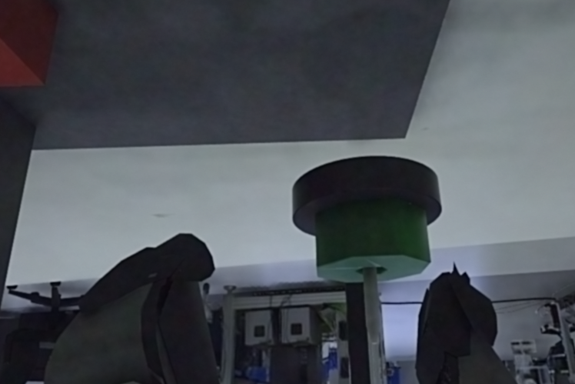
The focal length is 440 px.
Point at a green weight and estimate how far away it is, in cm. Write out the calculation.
Location: (388, 231)
Opposite edges: (315, 242), (428, 238)
Apparent size = sqrt((428 - 315)^2 + (242 - 238)^2) = 113 px
True size: about 3.9 cm
Distance from the camera = focal length * true size / apparent size = 440 * 3.9 / 113 = 15.2 cm
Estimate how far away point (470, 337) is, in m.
0.104
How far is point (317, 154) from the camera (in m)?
0.281
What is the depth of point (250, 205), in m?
0.361
